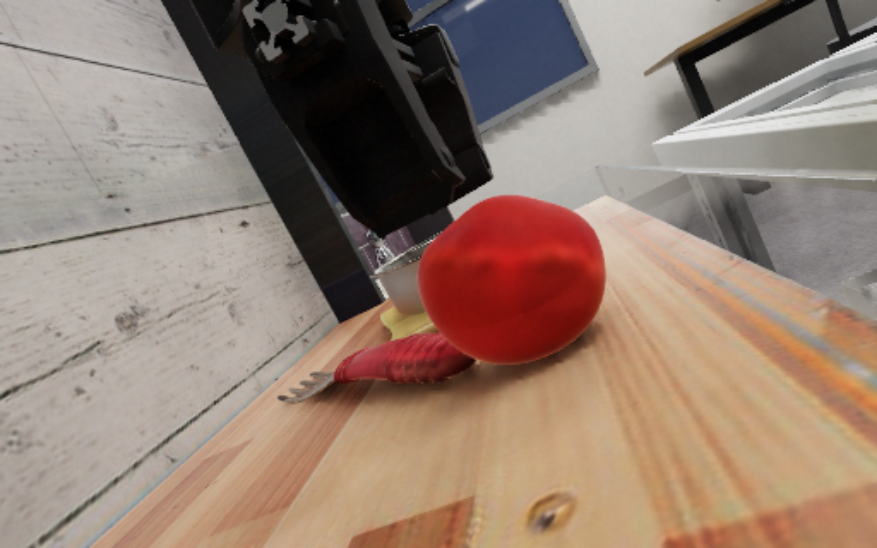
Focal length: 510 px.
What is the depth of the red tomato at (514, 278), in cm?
14.7
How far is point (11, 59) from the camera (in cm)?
26.1
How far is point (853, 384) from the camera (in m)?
0.082
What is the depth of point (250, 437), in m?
0.234
